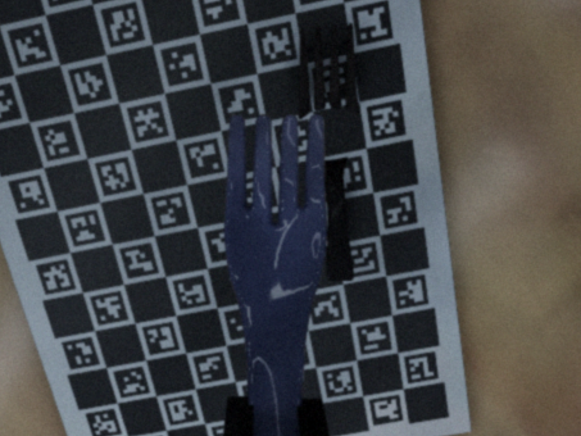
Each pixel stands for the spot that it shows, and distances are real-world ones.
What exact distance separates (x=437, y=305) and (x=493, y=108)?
92 millimetres

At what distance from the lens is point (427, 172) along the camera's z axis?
232 mm

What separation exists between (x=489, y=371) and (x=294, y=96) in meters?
0.167

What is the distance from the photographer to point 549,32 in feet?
0.751

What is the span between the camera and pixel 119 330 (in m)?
0.242

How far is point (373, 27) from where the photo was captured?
217 mm

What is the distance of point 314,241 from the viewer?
0.436 feet

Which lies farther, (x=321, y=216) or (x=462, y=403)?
(x=462, y=403)

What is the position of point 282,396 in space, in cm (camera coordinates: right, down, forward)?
(-0.2, 4.8, 13.7)

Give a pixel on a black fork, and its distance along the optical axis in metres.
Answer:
(334, 175), 0.226 metres

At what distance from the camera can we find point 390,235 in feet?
0.780

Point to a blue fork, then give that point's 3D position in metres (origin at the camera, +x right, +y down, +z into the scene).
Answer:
[255,251], at (-0.009, 0.009, 0.134)

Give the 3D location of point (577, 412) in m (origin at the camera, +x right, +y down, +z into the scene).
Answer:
(0.147, 0.100, 0.273)

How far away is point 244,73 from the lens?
0.218 meters

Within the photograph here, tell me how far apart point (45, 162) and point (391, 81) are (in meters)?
0.153

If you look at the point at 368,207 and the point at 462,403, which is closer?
the point at 368,207

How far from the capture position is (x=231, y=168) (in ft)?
0.417

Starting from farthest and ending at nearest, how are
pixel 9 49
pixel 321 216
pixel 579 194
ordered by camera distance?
1. pixel 579 194
2. pixel 9 49
3. pixel 321 216

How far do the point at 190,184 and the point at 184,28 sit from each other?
6.4cm
